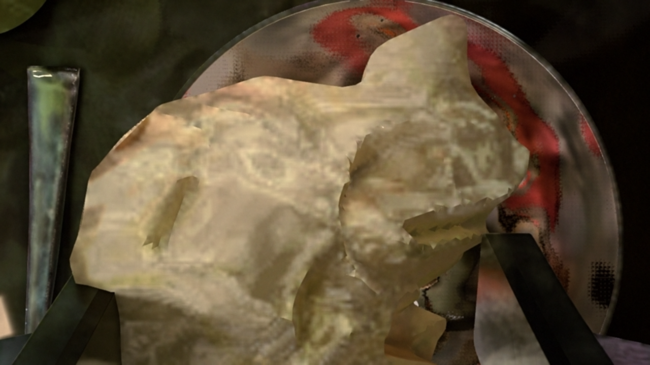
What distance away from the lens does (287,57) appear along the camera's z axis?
0.199m

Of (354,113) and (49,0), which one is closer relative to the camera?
(354,113)

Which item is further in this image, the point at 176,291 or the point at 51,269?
the point at 51,269

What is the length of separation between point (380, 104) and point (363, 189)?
0.013 m

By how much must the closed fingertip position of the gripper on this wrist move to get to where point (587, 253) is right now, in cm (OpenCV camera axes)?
(7.1, 0.2, 6.6)

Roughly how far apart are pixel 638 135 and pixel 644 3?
0.143 feet

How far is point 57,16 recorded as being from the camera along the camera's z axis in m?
0.238

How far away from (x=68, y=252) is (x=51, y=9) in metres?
0.082

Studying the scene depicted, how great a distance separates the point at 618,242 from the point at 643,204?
0.069 metres

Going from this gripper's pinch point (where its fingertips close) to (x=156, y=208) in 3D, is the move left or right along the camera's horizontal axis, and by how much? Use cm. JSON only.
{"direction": "left", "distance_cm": 2.1}

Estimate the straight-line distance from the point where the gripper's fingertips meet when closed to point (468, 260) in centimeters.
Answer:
11.7

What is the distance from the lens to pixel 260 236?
0.092 meters

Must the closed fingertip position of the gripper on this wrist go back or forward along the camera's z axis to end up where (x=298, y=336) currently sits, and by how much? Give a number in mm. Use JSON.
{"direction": "back", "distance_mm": 27}

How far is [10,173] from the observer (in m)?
0.238

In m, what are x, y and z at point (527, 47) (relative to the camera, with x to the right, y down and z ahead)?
(0.049, -0.033, 0.173)

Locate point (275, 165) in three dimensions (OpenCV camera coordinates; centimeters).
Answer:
(-0.7, -0.2, 10.0)

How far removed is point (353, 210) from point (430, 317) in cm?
3.6

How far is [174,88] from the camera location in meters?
0.237

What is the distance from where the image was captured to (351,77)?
0.216 metres

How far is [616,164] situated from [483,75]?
0.067 metres

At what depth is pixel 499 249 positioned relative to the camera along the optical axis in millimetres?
106

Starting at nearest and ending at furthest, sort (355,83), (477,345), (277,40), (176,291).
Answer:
(176,291) → (477,345) → (277,40) → (355,83)

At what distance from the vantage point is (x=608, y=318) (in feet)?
0.566

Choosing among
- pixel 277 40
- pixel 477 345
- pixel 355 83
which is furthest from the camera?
pixel 355 83

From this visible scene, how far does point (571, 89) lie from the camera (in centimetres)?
17.3

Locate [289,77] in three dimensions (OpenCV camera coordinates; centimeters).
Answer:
(-1.1, -3.1, 20.8)

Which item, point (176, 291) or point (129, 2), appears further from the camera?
point (129, 2)
